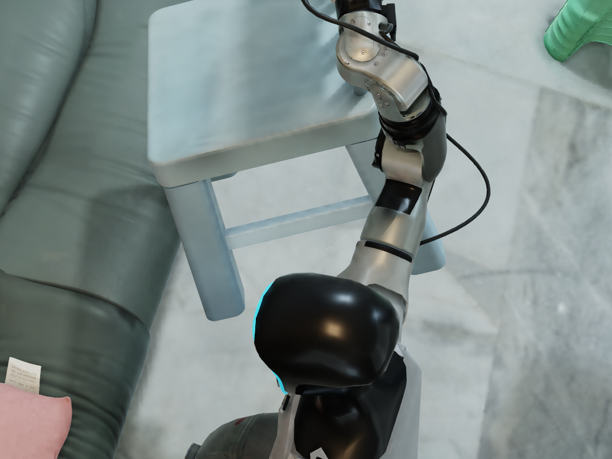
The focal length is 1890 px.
Checking: how far is pixel <272, 193> from my camera right now?
Answer: About 326 cm.
Estimate how far from the lens pixel <182, 155> is.
Answer: About 231 cm.
the depth at pixel <579, 237>?
Answer: About 336 cm.
Guess how far pixel <227, 7> is from the lens.
Answer: About 248 cm.
Can you tell me whether pixel <199, 405> or pixel <190, 101> is closer to the camera?
Answer: Pixel <190, 101>.
